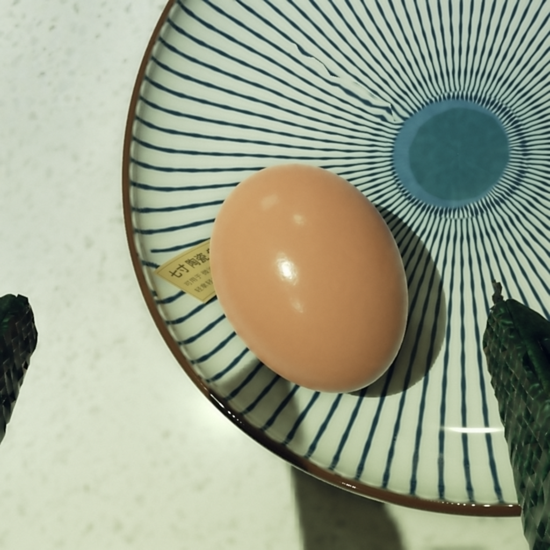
- What would you say the width of the egg seen at column 275, row 243 is?
- 41 mm
